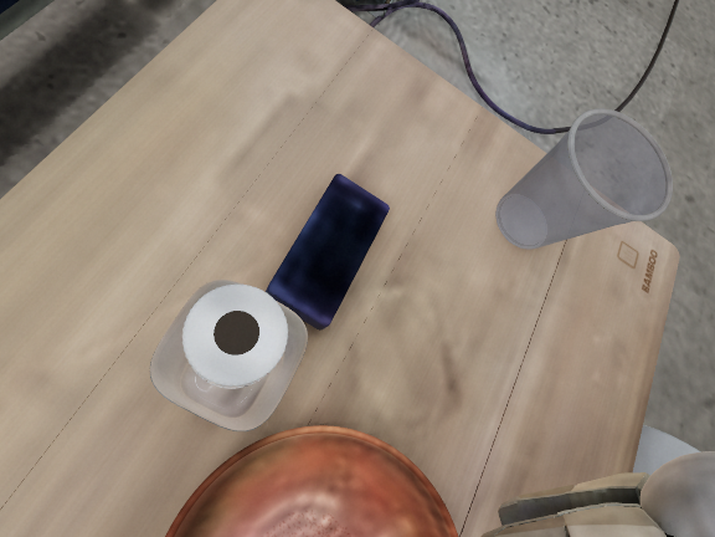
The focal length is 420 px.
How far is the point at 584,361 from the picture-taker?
17.77 inches

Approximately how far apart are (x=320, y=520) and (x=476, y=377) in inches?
7.33

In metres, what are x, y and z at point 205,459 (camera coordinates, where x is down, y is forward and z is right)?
(0.144, 0.314, -0.116)

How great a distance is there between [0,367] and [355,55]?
0.443m

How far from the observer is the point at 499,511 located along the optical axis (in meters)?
0.315

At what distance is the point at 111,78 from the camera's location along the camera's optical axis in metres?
0.853

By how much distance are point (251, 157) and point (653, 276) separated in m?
0.478

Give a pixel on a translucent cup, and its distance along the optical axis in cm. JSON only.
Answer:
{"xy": [631, 163], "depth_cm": 40.7}

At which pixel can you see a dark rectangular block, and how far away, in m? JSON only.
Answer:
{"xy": [328, 241], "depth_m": 0.370}

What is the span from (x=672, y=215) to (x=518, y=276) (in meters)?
1.098

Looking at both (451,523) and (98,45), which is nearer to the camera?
(451,523)

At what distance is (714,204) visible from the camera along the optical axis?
52.73 inches

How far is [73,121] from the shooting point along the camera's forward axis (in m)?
0.803

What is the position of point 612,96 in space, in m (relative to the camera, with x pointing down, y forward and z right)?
(-0.527, 1.346, 0.776)

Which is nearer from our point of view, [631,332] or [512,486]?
[512,486]

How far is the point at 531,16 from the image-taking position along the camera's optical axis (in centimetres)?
134.2

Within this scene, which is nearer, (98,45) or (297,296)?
(297,296)

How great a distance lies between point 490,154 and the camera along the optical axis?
496mm

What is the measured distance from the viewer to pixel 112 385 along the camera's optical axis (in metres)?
0.308
